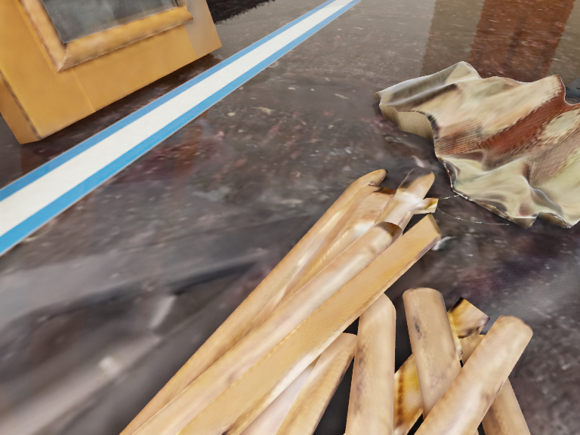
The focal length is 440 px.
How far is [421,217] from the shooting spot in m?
0.348

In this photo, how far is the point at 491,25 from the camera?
2.884 feet

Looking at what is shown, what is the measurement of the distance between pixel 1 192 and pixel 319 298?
0.277 m

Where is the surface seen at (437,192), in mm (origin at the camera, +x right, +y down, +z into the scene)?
(126, -21, 378)

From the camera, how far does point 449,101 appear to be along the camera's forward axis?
0.443 meters

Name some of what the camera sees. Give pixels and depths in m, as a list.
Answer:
- beige cloth rag (526, 171): 0.380 m

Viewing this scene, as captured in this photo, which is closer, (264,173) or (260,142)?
(264,173)

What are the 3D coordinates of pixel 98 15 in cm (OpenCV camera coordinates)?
(-20.1, -21.2, 46.5)

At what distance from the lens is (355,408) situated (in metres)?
0.200

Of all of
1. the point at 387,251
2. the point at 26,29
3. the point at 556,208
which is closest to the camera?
the point at 387,251

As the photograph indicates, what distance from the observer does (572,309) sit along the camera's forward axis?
10.86 inches

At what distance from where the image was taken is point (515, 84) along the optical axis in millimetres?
427

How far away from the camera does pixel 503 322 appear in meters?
0.243

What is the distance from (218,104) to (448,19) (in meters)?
0.631

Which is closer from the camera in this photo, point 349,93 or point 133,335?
point 133,335

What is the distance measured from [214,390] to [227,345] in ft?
0.112

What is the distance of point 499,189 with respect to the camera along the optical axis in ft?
1.194

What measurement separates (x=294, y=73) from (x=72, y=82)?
0.286 metres
